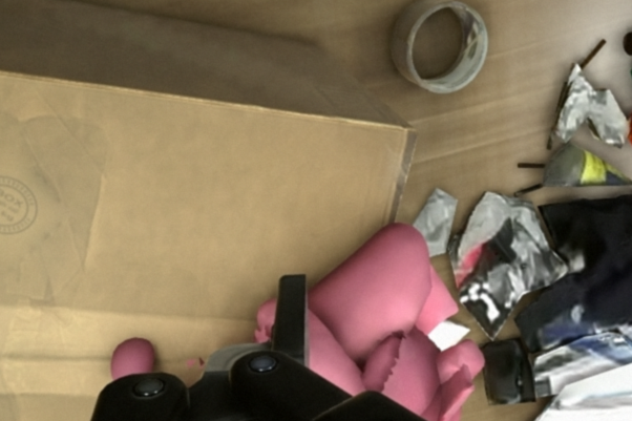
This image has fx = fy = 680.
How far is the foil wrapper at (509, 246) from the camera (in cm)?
77.9
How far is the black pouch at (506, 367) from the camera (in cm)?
86.8
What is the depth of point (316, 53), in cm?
60.2
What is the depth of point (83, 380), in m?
0.451
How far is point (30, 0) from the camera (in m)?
0.539
